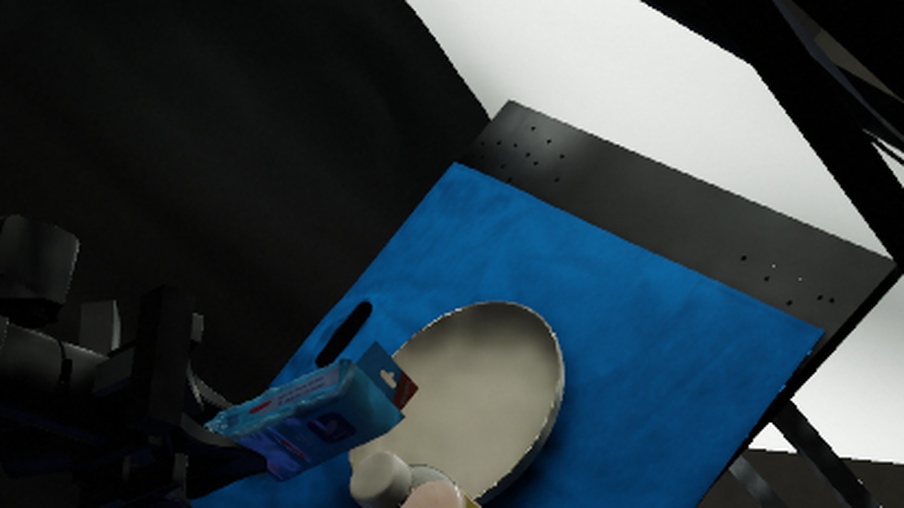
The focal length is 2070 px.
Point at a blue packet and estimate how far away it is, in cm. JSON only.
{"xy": [325, 423], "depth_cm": 160.9}
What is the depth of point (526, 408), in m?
1.622
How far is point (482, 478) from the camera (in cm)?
159.8
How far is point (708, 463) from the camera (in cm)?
148.9
